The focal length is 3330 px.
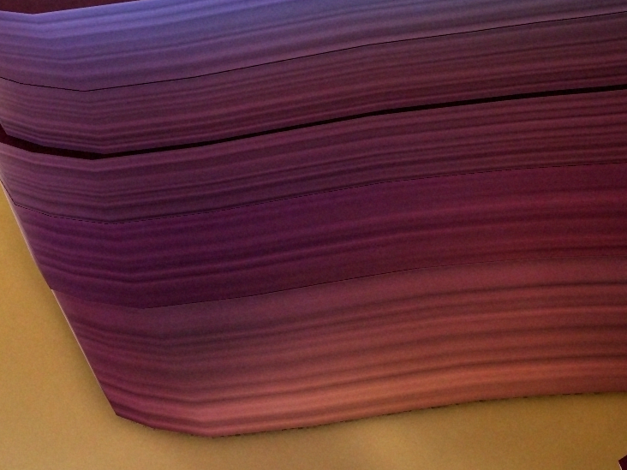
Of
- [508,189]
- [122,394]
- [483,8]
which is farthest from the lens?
[122,394]

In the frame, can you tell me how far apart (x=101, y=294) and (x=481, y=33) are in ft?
0.33

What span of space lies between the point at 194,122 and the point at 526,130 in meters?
0.06

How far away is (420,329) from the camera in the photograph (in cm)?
59.2

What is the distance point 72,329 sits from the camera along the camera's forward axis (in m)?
0.62

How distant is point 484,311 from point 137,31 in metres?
0.09

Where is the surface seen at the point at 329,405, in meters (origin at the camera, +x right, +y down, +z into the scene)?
(0.003, 0.031, 0.600)

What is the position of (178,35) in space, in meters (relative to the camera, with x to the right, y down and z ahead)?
(-0.022, -0.032, 0.541)

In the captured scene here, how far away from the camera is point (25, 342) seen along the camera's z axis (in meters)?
0.64

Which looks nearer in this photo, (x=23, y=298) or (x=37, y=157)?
(x=37, y=157)

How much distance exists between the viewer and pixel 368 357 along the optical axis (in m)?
0.60

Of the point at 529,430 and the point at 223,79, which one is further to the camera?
the point at 529,430

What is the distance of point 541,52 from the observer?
544mm

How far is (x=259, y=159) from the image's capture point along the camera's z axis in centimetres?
57.1

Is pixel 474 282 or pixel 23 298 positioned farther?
pixel 23 298

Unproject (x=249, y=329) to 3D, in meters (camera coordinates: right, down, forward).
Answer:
(-0.011, 0.017, 0.597)

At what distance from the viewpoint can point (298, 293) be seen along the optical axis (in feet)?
1.95

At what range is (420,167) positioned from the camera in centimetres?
57.3

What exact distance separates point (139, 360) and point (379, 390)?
4.5 centimetres

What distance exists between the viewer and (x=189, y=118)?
0.56m

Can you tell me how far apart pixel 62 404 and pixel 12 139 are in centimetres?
6.5

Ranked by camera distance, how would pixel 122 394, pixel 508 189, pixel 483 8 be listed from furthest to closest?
1. pixel 122 394
2. pixel 508 189
3. pixel 483 8
